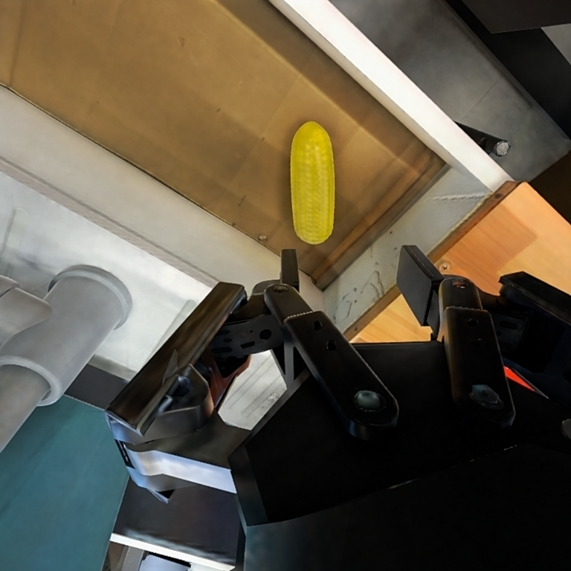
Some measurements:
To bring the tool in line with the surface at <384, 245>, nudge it right.
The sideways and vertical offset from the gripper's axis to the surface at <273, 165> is 4.0cm left and 2.3cm up.
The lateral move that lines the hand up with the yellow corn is 0.8cm left.
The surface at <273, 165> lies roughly 13.9cm from the fingertips.
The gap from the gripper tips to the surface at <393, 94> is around 8.9cm.
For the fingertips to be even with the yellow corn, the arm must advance 10.1cm.
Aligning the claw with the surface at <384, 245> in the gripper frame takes 5.0cm right and 3.4cm down.
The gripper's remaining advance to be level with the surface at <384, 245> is 10.5cm.
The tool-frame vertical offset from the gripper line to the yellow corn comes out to 2.6cm up.
